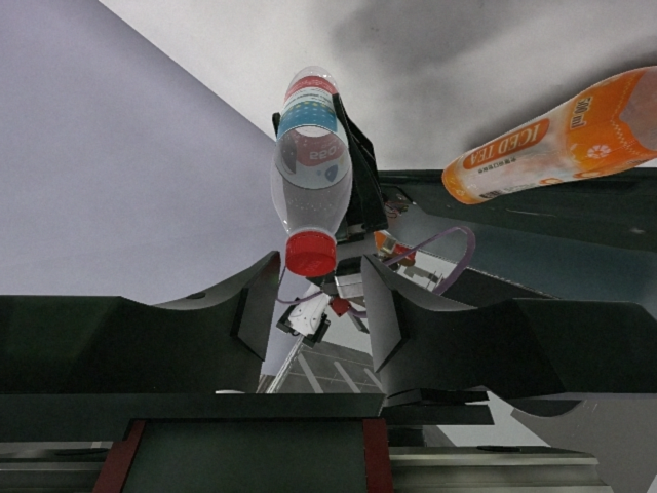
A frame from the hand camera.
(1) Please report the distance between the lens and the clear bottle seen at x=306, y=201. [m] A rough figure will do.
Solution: around 0.14m
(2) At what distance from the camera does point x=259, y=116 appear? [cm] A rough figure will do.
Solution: around 59cm
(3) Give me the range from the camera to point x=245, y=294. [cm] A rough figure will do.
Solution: around 9cm
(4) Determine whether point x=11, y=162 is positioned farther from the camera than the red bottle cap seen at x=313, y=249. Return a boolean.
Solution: true
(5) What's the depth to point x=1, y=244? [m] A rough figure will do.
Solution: around 0.52m
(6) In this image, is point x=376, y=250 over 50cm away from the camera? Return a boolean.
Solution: false
